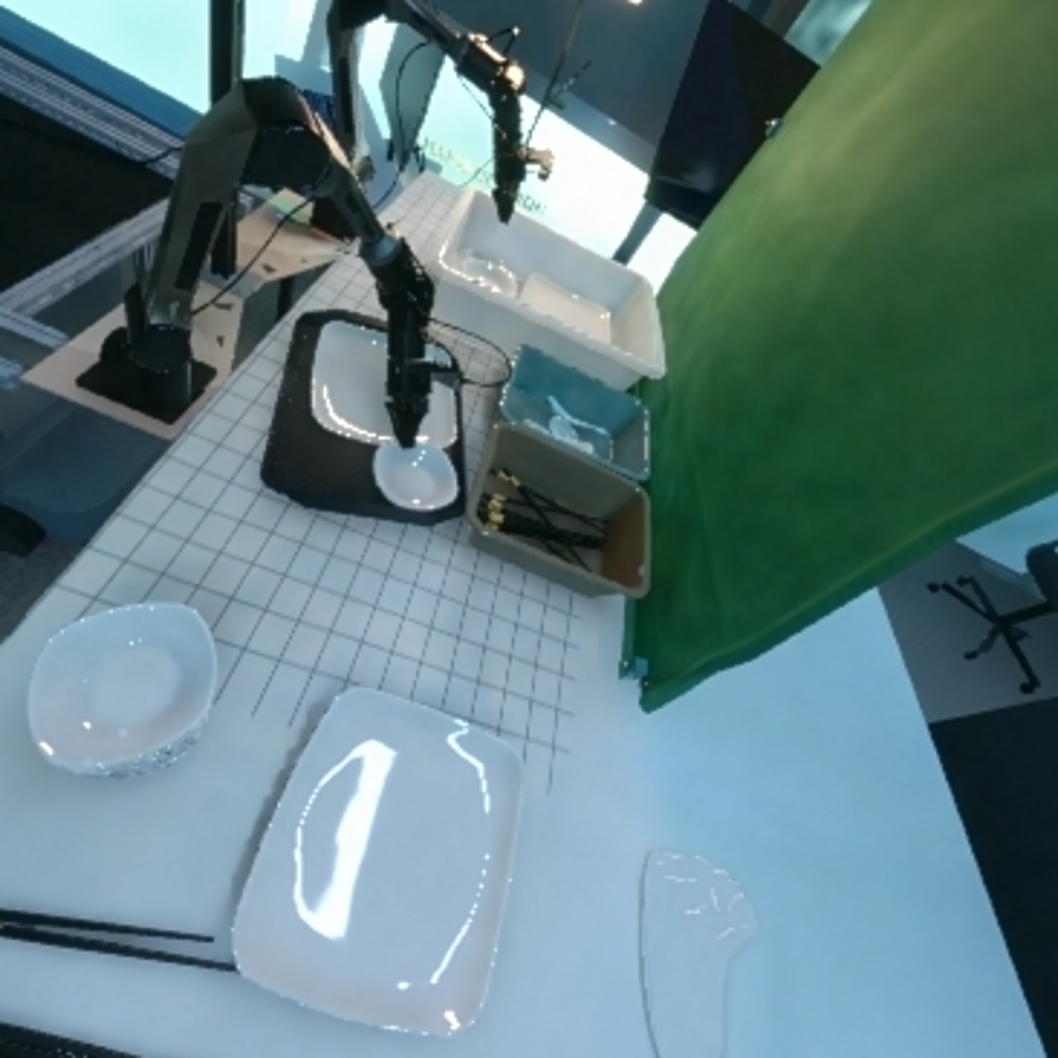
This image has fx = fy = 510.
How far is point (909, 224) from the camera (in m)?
0.64
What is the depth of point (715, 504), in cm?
76.4
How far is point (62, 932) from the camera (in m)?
0.41
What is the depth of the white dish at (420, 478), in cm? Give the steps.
Physical size: about 12.4 cm
Opposite edges: (376, 476), (456, 476)
Size in the image = 456 - 376 = 80 px
Distance from the camera = focal length * physical size / size in the image = 510 * 12.4 / 80 = 79.0 cm
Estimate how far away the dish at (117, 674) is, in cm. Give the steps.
Physical size: about 12.6 cm
Opposite edges: (103, 613), (139, 757)
Size in the image = sqrt((139 - 103)^2 + (757 - 613)^2) = 148 px
Distance from the camera = focal length * physical size / size in the image = 510 * 12.6 / 148 = 43.4 cm
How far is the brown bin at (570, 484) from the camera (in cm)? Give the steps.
Physical size: about 30.0 cm
Opposite edges: (477, 479), (649, 553)
Size in the image = sqrt((649 - 477)^2 + (553 - 479)^2) = 187 px
Distance from the camera = focal length * physical size / size in the image = 510 * 30.0 / 187 = 81.8 cm
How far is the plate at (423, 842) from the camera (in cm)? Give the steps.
Physical size: about 24.0 cm
Opposite edges: (269, 823), (505, 902)
Size in the image = sqrt((505 - 269)^2 + (902 - 823)^2) = 249 px
Distance from the camera = focal length * physical size / size in the image = 510 * 24.0 / 249 = 49.2 cm
